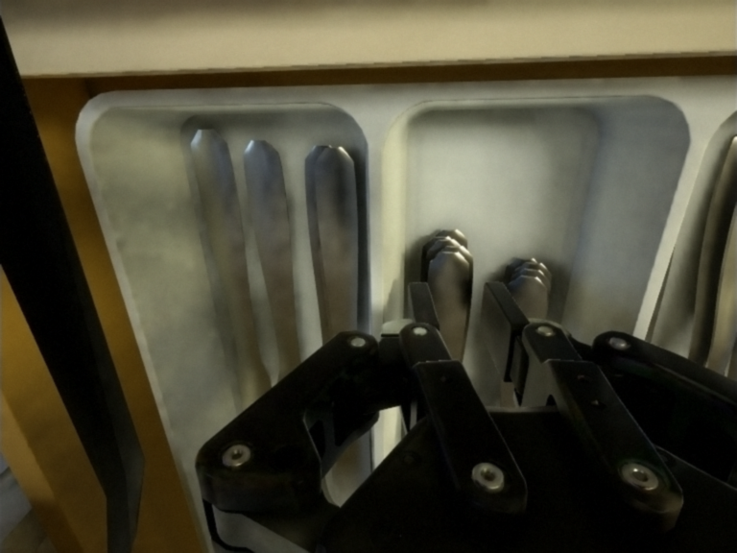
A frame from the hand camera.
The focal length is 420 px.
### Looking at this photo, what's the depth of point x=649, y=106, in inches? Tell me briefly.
The estimated depth of point x=649, y=106 from the camera is 5.0 inches.

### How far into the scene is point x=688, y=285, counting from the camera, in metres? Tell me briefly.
In this image, the depth of point x=688, y=285 is roughly 0.189 metres.

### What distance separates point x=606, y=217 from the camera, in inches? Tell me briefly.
Point x=606, y=217 lies at roughly 6.5 inches from the camera.

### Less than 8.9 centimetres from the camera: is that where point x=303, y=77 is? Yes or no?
No

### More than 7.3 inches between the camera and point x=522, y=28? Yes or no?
No

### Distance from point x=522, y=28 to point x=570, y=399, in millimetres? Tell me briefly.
distance from point x=570, y=399 to point x=522, y=28 is roughly 77 millimetres

